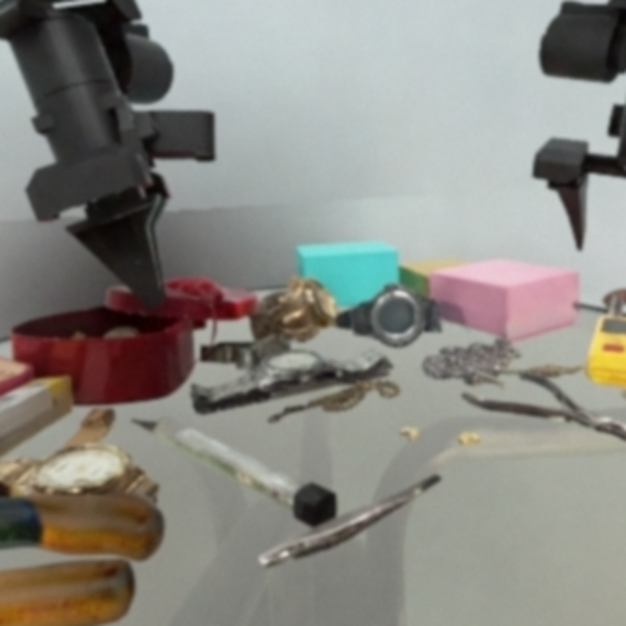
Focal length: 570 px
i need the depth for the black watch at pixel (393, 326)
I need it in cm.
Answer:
48.8 cm
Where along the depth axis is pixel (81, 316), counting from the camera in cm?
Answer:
49.1 cm
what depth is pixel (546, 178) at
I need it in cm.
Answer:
48.3 cm
